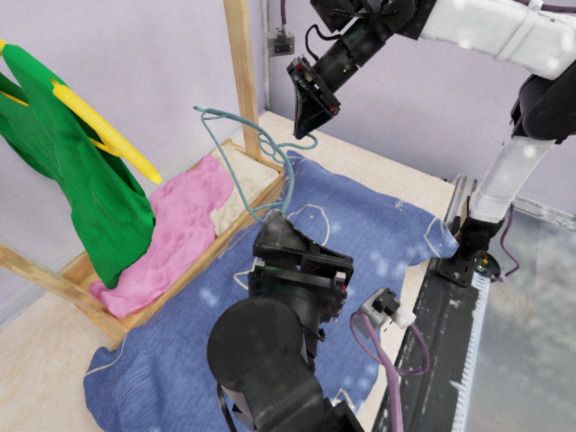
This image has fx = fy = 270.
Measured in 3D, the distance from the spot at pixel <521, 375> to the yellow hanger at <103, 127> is 79.3cm.
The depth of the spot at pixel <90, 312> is 51.6cm.
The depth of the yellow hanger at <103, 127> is 25.2cm.
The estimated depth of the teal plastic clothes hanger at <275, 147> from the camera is 47.1cm.
